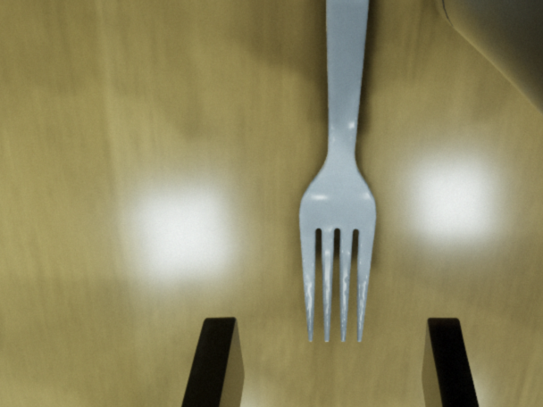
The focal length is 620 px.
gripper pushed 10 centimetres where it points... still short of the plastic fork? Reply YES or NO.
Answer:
NO
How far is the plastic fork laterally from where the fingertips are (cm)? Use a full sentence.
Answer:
The left/right gap between the gripper fingers and the plastic fork measures 0.2 centimetres right.
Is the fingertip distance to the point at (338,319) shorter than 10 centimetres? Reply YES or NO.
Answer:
YES
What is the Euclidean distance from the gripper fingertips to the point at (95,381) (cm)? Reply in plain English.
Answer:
Straight-line range from the fingertips to the point at (95,381): 13.7 centimetres.
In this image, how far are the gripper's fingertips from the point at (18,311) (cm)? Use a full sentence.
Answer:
The point at (18,311) is located 13.8 centimetres from the end effector's fingertips.
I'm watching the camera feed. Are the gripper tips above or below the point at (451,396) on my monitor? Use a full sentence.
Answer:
The gripper tips appear above the point at (451,396) in the image.
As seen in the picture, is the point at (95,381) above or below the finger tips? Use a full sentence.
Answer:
In the picture, the point at (95,381) is below the finger tips.
